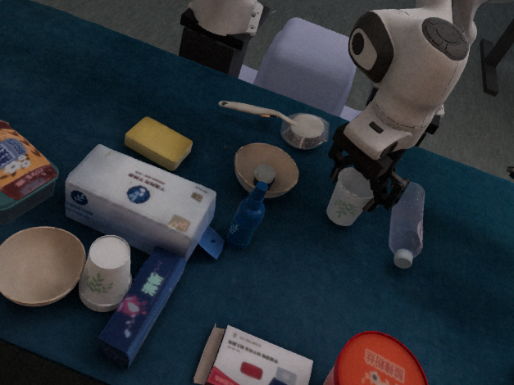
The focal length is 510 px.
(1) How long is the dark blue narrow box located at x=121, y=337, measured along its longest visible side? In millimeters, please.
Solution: About 166mm.
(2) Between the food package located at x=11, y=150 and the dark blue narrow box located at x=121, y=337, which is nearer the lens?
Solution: The dark blue narrow box.
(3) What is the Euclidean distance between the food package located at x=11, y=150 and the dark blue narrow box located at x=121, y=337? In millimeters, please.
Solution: About 323mm.
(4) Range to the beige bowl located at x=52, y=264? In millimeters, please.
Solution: About 735mm.
